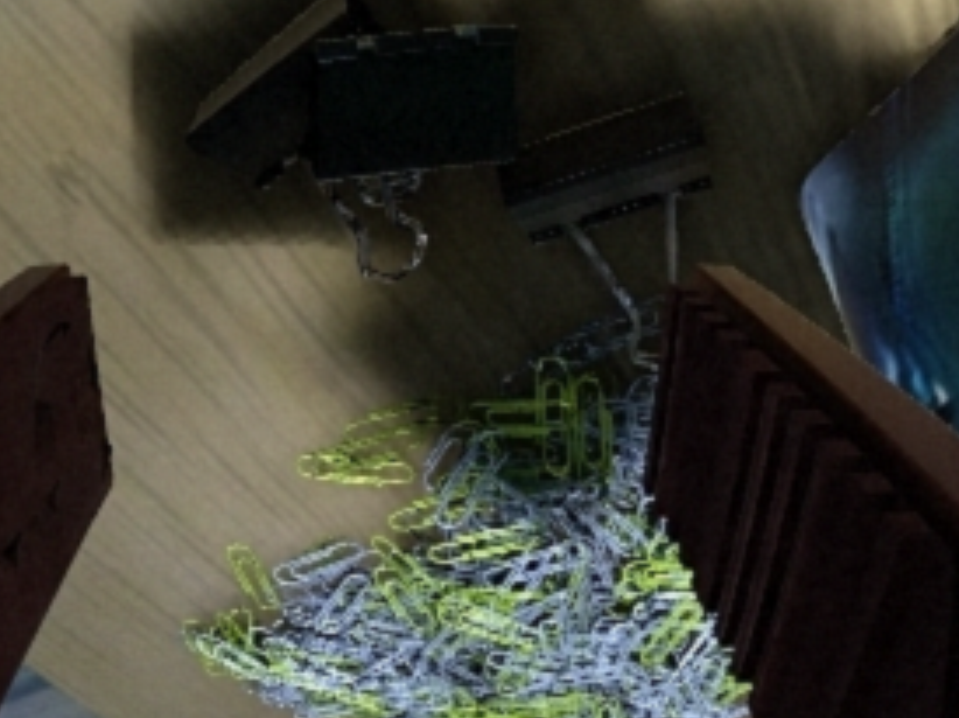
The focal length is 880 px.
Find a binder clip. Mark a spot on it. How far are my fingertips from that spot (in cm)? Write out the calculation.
Where the fingertips would meet: at (380, 381), depth ≈ 7.8 cm
Binder clip: at (414, 99), depth ≈ 14.9 cm
Forward = object depth − fingertip depth = 14.9 − 7.8 = 7.1 cm
Right of the fingertips ≈ 0.7 cm
Down from the fingertips ≈ -5.1 cm
Distance = √(forward² + right² + down²) = √(7.1² + 0.7² + (-5.1)²) = 8.8 cm
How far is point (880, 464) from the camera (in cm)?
4.3
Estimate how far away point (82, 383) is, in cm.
7.3
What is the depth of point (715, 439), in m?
0.063
